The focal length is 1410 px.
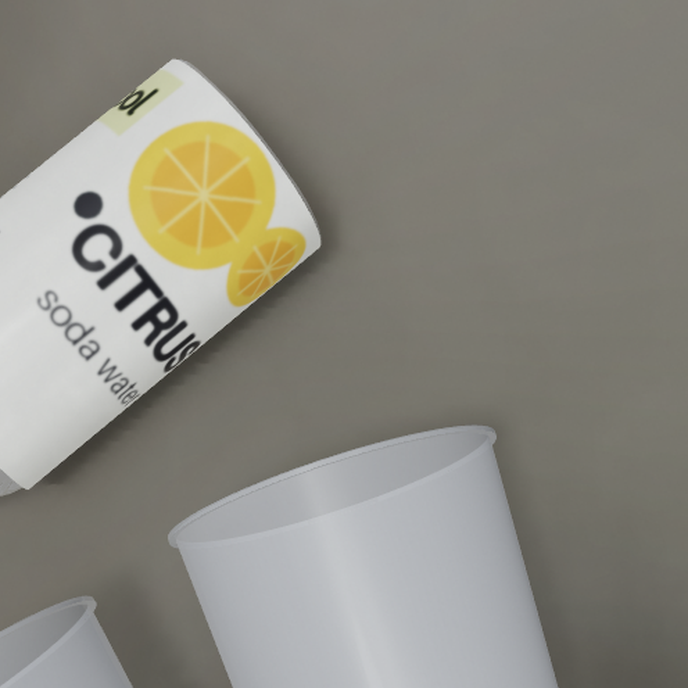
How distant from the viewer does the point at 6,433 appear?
336mm

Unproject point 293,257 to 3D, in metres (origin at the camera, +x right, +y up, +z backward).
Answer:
(-0.013, 0.022, -0.362)

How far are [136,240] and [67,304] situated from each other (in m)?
0.02

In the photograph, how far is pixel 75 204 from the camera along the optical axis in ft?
1.11

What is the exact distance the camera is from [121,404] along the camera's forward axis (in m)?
0.36

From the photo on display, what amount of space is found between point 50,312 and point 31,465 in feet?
0.13

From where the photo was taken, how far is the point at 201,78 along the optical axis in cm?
34.9

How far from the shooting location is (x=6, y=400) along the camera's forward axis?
333 millimetres

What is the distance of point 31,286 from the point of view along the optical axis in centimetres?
33.4

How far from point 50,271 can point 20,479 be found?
0.173ft

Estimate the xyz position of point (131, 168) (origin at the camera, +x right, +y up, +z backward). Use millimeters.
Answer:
(-51, 41, -341)

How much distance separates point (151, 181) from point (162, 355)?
0.142ft

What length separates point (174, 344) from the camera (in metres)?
0.35

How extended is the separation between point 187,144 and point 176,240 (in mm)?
23

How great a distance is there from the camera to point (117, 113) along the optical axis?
0.35m

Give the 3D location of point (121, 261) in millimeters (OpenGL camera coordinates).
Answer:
(-53, 19, -337)

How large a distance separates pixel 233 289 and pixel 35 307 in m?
0.05

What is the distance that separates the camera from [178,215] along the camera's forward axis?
340 mm
